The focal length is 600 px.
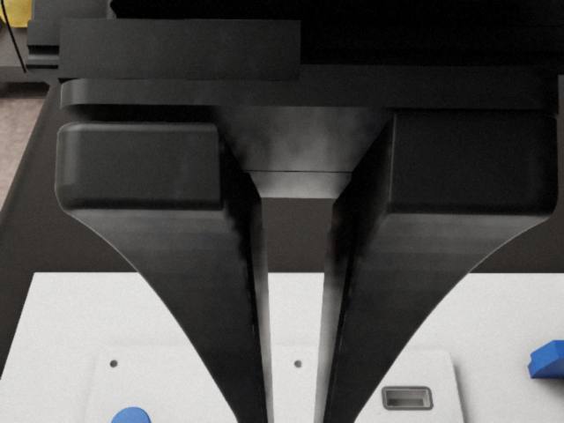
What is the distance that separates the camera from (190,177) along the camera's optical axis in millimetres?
70

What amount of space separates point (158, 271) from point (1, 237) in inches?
11.93

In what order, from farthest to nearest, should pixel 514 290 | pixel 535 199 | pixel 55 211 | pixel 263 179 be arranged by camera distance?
pixel 55 211, pixel 514 290, pixel 263 179, pixel 535 199

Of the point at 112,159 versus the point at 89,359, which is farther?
the point at 89,359

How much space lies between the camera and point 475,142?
69 mm

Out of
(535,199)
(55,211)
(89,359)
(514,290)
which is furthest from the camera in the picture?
(55,211)

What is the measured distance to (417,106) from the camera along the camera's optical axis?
6.9 centimetres

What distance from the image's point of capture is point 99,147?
70mm

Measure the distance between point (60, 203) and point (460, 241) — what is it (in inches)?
2.06

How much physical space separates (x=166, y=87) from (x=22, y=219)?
1.093ft

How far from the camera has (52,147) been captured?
1.336 feet

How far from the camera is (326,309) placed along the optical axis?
146 mm

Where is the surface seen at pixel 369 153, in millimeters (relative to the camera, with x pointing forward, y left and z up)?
(90, -13, 9)

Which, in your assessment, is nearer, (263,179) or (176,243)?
(176,243)

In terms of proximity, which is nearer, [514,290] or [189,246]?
[189,246]

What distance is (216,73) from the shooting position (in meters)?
0.071

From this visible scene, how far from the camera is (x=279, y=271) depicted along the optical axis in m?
0.343

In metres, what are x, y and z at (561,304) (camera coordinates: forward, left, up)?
(0.321, -0.151, -0.050)

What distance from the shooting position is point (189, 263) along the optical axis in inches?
3.65

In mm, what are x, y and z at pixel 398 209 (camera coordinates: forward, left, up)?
(69, -14, 0)

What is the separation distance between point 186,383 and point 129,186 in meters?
0.234

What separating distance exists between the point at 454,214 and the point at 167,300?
5.5cm

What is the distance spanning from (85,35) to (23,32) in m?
1.823
